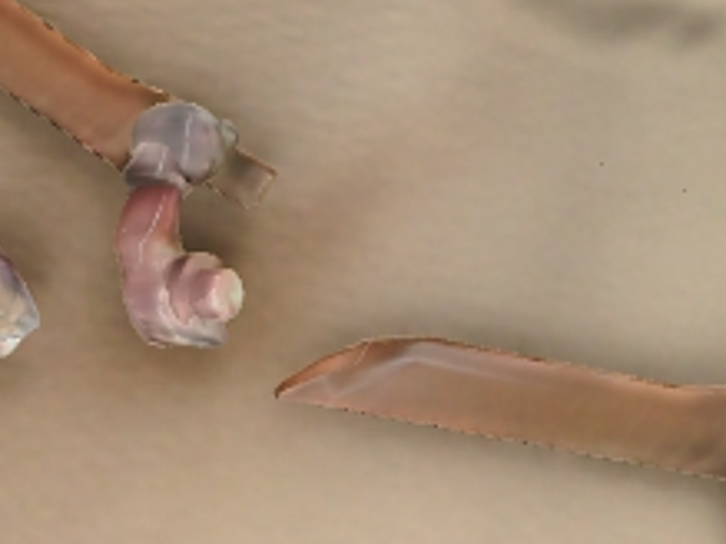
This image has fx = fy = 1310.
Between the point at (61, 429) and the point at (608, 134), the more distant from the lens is the point at (608, 134).
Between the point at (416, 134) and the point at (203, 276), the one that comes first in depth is the point at (203, 276).
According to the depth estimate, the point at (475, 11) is 154 mm from the camera.
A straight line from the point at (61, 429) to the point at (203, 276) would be 22 mm long.
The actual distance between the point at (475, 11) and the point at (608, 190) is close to 26 mm.
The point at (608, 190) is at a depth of 147 mm.
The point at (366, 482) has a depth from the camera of 131 mm.
